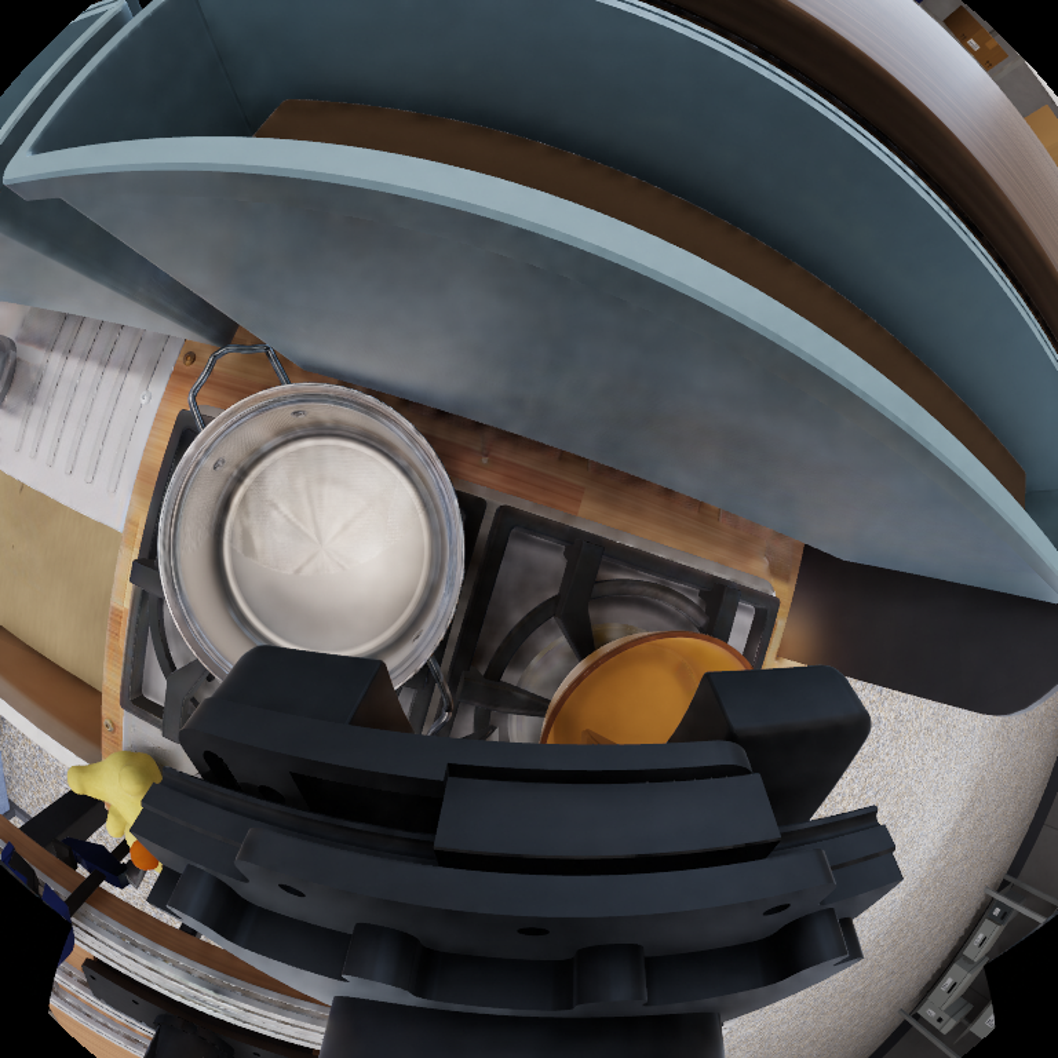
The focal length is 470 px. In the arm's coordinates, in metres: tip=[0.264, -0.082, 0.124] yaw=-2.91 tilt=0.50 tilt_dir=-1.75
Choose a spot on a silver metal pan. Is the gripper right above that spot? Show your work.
Silver metal pan: at (265, 522)
Spot straight below the gripper: (526, 711)
Offset right in the picture ≈ -0.098 m
Offset up in the picture ≈ 0.070 m
Picture right, in the arm's axes = (cos(yaw), sin(yaw)) = (cos(-2.91), sin(-2.91)) = (-0.973, -0.230)
Picture up, in the arm's axes = (-sin(yaw), cos(yaw)) = (0.230, -0.973)
Move = offset right × picture right + offset up × picture up = -0.098 × (-0.973, -0.230) + 0.070 × (0.230, -0.973) = (0.111, -0.046) m
Goal = tip + move = (0.264, -0.082) + (0.111, -0.046) = (0.375, -0.128) m
Length of the move = √(0.111² + (-0.046)²) = 0.120 m
Lined up (within 0.02 m)? 0.120 ≥ 0.02, so no
